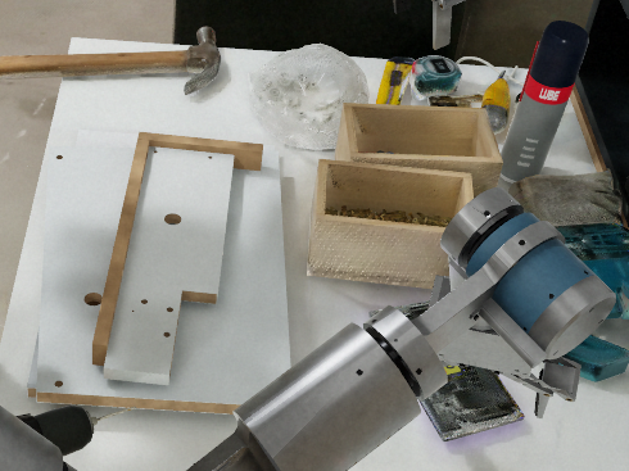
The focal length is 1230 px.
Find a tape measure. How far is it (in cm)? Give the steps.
Pixel: (429, 78)
Edge pixels: (409, 81), (460, 70)
Span in pixels = √((460 − 409)² + (81 − 70)²) = 52 px
Physical span ≈ 6.7 cm
Depth = focal length × physical span / span in pixels = 1230 × 6.7 / 52 = 158.5 cm
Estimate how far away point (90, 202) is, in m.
1.340
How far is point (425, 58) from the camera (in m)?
1.600
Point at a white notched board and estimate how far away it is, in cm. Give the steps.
Pixel: (150, 257)
Edge pixels: (114, 245), (220, 269)
Span in pixels = √((220 − 114)² + (269 − 245)²) = 109 px
Physical span ≈ 11.0 cm
Depth = focal length × physical span / span in pixels = 1230 × 11.0 / 109 = 124.1 cm
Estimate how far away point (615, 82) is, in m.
1.574
